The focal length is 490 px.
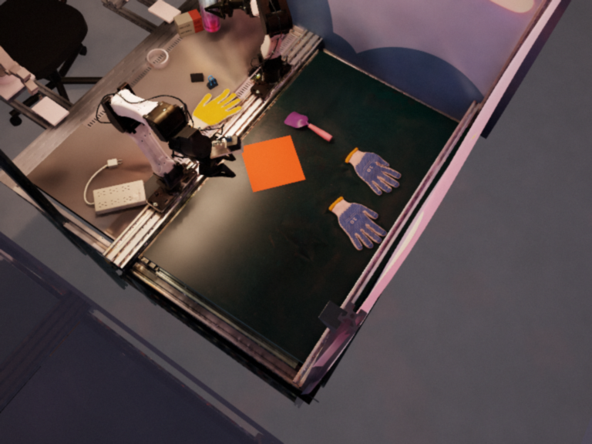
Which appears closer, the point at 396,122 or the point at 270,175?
the point at 270,175

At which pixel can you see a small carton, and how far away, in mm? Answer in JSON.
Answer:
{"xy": [185, 27], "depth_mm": 2015}

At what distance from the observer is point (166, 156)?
1.564 m

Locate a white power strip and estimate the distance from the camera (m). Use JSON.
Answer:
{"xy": [112, 196], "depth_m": 1.709}

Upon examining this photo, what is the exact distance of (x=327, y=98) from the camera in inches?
76.92

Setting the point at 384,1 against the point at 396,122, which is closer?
the point at 384,1

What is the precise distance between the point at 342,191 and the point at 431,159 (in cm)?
37.3

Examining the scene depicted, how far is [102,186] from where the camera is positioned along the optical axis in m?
1.754

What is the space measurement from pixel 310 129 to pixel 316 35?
0.489 meters

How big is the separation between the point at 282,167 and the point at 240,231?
0.972 feet

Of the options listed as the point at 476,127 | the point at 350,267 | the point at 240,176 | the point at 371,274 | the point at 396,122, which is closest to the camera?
the point at 476,127

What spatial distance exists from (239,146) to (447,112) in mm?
1069

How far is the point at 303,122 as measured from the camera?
1870 mm

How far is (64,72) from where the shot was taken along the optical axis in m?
2.761

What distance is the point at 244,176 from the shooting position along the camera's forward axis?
1.793m

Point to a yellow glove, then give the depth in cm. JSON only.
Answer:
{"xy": [219, 114], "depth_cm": 188.9}

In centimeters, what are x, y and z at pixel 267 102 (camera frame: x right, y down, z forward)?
(-11.2, -47.4, 194.3)

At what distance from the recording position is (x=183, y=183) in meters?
1.736

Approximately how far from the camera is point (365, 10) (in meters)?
1.834

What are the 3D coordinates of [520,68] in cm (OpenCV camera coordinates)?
(75.7, -51.5, 164.3)
